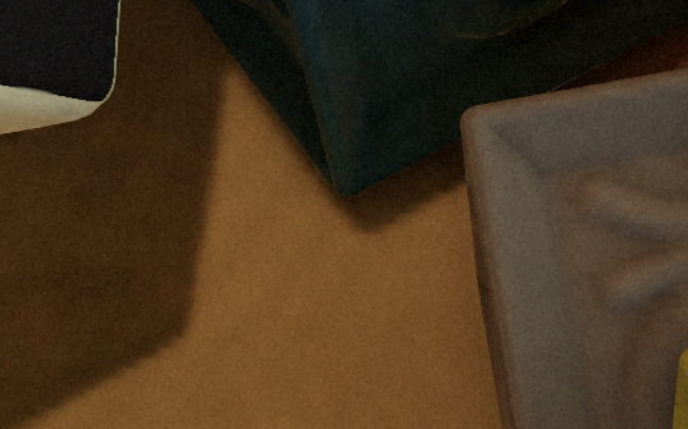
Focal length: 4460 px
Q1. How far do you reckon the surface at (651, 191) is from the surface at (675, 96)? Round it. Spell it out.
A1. one centimetre

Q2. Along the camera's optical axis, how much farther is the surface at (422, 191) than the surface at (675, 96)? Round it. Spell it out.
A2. seven centimetres

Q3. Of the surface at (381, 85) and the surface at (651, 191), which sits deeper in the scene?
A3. the surface at (381, 85)

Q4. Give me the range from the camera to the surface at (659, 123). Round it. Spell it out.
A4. forty-four centimetres

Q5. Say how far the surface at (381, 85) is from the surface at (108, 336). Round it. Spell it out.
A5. four centimetres

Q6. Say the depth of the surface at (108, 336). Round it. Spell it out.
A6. fifty-one centimetres

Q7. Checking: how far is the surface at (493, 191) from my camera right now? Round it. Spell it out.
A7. forty-four centimetres

